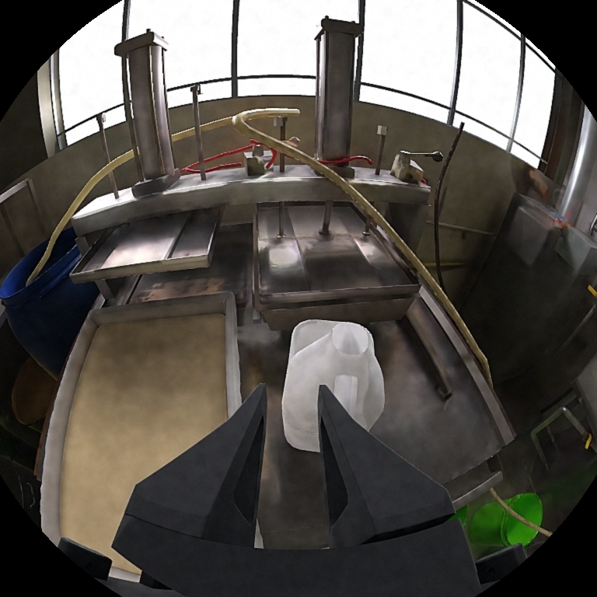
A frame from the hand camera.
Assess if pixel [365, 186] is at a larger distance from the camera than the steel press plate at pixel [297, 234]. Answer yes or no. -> no
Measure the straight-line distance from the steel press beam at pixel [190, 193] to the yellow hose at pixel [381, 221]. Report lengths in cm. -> 40.7 cm
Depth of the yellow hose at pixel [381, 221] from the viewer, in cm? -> 45.8 cm
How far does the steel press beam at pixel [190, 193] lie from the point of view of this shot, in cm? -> 44.1 cm
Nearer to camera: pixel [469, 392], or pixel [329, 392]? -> pixel [329, 392]
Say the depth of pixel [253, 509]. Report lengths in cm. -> 6.5 cm
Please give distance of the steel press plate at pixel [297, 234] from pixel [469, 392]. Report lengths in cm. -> 57.8 cm
